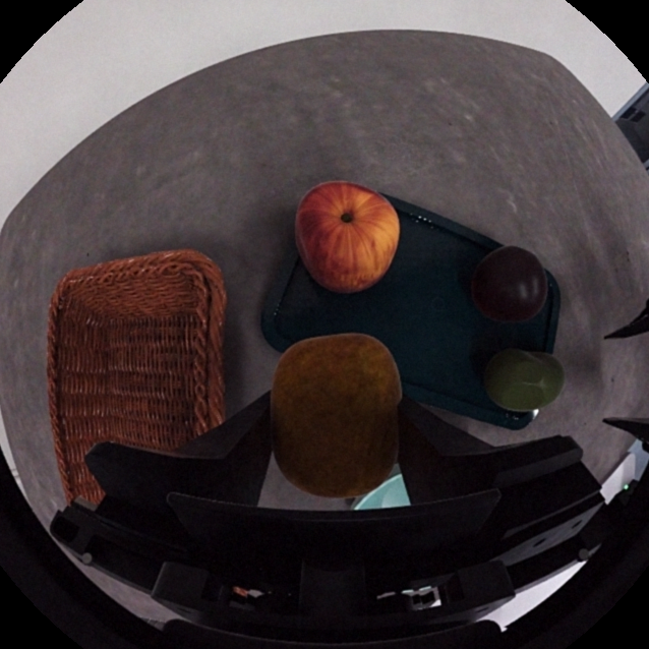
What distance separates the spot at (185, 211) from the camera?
approximately 24.4 cm
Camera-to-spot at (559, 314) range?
approximately 21.9 cm
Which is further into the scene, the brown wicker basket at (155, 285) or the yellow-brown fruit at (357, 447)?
the brown wicker basket
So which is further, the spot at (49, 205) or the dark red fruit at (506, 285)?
the spot at (49, 205)
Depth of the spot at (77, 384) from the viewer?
approximately 18.7 cm
